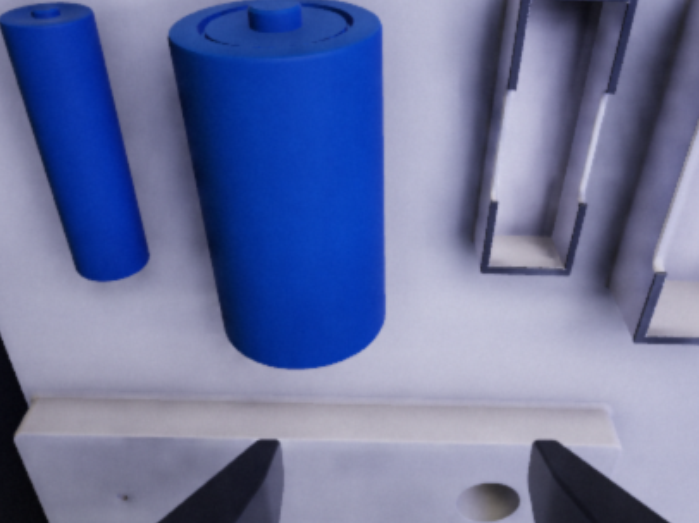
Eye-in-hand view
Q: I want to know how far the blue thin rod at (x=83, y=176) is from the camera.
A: approximately 128 mm
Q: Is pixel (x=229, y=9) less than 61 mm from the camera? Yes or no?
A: no
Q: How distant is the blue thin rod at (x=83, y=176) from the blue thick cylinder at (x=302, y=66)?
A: approximately 53 mm
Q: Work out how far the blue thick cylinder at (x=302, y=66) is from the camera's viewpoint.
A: approximately 97 mm
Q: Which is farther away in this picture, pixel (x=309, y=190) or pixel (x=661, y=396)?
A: pixel (x=661, y=396)
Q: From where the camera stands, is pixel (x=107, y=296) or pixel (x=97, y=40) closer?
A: pixel (x=97, y=40)
